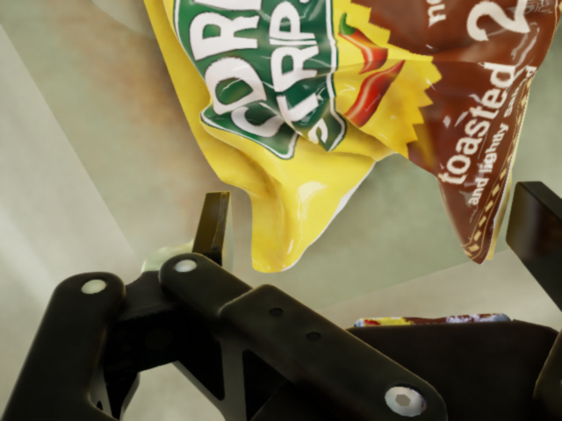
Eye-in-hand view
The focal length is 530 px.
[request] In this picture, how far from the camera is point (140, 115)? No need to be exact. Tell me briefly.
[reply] 19cm or so.
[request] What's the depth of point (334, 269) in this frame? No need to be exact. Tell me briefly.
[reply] Depth: 22cm.
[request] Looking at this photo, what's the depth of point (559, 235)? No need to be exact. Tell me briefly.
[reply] The depth is 13cm.
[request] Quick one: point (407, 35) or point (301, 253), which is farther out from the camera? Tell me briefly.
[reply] Point (301, 253) is further away.
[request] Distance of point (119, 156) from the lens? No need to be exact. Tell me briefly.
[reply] Depth: 20cm.
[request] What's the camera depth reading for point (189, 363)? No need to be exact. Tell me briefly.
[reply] Estimated at 12cm.
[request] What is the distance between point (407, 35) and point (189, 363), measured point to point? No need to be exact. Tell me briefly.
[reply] Somewhere around 9cm.
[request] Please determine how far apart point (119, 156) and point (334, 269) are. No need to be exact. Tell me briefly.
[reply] I get 10cm.
